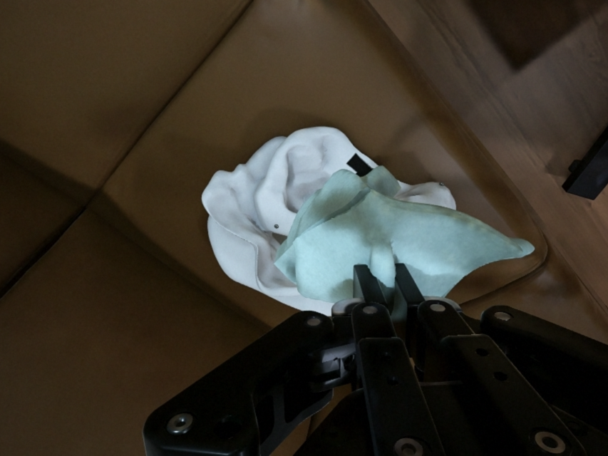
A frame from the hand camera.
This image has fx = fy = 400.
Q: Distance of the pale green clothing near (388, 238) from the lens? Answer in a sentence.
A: The pale green clothing near (388, 238) lies at roughly 159 millimeters from the camera.
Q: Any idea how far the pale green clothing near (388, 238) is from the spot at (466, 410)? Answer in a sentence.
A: The pale green clothing near (388, 238) and the spot at (466, 410) are 82 millimeters apart.
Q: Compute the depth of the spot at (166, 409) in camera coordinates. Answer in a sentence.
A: The camera sees the spot at (166, 409) at a depth of 86 millimeters.
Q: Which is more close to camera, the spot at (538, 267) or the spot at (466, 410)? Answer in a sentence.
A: Between the spot at (538, 267) and the spot at (466, 410), the one more in the foreground is the spot at (466, 410).
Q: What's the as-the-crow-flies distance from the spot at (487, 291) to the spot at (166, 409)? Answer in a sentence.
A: The segment joining the spot at (487, 291) and the spot at (166, 409) has a length of 701 millimeters.
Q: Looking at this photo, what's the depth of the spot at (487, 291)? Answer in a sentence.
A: Along the camera's viewing axis, the spot at (487, 291) is 688 millimeters out.
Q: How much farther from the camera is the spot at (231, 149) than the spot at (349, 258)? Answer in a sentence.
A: In this image, the spot at (231, 149) is behind the spot at (349, 258) by roughly 396 millimeters.
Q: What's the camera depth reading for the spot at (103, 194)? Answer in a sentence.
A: From the lens, the spot at (103, 194) is about 681 millimeters away.
